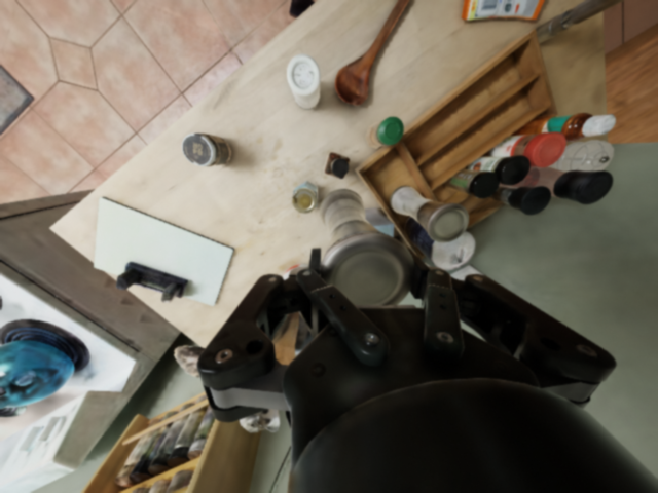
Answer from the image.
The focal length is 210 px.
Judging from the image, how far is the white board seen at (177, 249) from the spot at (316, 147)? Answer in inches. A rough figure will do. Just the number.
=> 17
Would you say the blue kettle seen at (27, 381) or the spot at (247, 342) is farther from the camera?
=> blue kettle seen at (27, 381)
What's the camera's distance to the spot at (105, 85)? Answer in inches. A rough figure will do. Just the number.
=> 44
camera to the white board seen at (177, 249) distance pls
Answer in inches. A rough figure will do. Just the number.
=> 21
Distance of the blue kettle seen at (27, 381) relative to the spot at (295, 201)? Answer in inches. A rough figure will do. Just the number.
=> 33
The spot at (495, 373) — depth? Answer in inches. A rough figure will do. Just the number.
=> 3
